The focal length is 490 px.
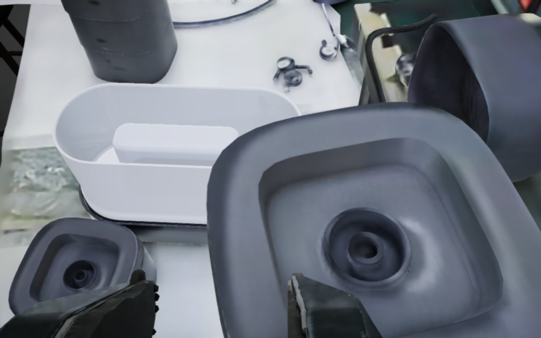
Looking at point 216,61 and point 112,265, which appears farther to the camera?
point 216,61

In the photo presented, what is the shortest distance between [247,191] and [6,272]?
333 mm

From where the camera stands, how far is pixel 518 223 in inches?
4.54

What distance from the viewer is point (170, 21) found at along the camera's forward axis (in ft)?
1.581

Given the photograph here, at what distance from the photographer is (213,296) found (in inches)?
14.36

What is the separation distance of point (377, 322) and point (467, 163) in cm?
4.7

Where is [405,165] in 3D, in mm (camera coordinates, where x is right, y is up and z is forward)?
(38, 1, 138)

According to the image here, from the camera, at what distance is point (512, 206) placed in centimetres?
11.8

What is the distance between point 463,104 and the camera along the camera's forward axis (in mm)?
309

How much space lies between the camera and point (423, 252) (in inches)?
4.88

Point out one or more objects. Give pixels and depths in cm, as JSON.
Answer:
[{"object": "black cord", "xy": [392, 30], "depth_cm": 31.7}, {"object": "small round pronged fitting", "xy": [285, 64], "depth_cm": 48.6}, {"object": "dark grey tapered column", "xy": [122, 33], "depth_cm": 43.0}, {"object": "dark cable", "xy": [186, 24], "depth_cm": 52.6}]

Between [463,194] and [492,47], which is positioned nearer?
[463,194]

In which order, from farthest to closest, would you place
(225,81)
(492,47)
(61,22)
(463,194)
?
(61,22)
(225,81)
(492,47)
(463,194)

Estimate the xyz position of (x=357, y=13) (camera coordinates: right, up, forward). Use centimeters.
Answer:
(6.6, 11.8, 37.0)

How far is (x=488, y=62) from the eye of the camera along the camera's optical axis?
0.742 feet

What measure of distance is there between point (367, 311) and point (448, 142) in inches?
1.94

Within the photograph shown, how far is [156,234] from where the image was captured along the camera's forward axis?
37.2 cm

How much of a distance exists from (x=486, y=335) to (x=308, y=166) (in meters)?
0.058
